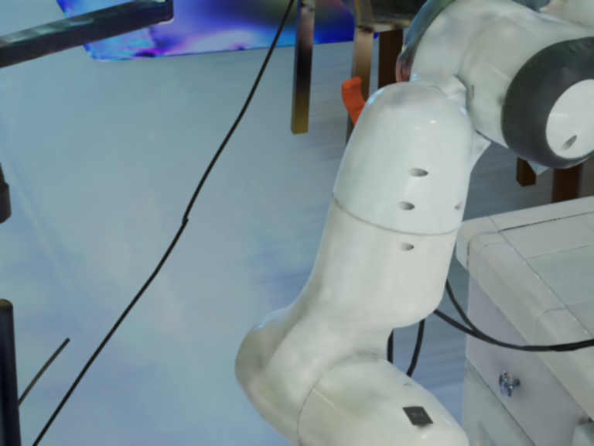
In this photo, of point [372, 134] and point [544, 360], the one closer to the camera is point [372, 134].
The camera is separated from point [424, 60] by 1.66 m.
Point [372, 134] and point [272, 378] are 0.25 m apart.
The scene depth at point [59, 431] is 3.65 m.
From where the picture was taken, point [418, 245] is about 1.62 m away.
distance from point [59, 431] to point [424, 60] is roughly 2.13 m
The z-distance from the camera to point [493, 221] is 2.51 m.
